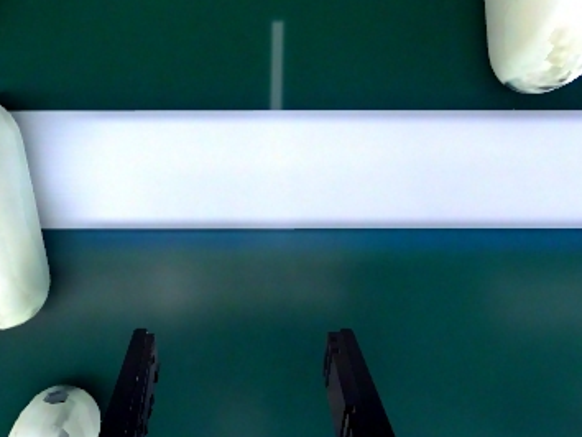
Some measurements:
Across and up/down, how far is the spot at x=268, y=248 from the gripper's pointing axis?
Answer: right: 1.3 cm / down: 1.5 cm
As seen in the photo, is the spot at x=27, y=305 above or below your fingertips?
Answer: above
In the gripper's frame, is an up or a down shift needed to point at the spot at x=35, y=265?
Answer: down
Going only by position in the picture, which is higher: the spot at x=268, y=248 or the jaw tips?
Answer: the spot at x=268, y=248
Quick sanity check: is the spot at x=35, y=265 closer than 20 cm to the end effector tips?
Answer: yep
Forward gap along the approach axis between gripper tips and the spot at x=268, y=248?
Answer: 7.3 cm
